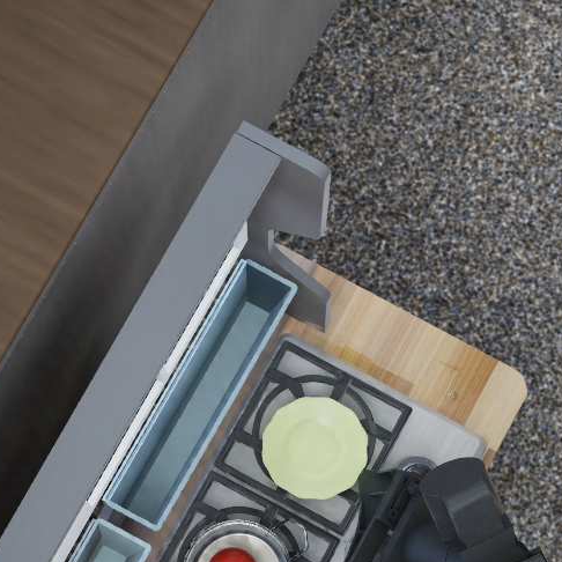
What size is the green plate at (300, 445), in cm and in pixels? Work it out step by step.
True size ~ 9.5 cm
Edges: (262, 448), (366, 448)
Size in pixels = 366 - 262 = 104 px
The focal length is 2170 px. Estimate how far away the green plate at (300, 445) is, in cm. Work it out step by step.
Depth = focal length * true size / size in pixels = 2170 * 9.5 / 104 = 198.2 cm
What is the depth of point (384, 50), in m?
2.668
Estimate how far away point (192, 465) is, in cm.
185.5
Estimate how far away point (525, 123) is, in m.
2.655
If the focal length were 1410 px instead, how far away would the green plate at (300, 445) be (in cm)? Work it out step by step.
Depth = focal length * true size / size in pixels = 1410 * 9.5 / 104 = 128.8 cm
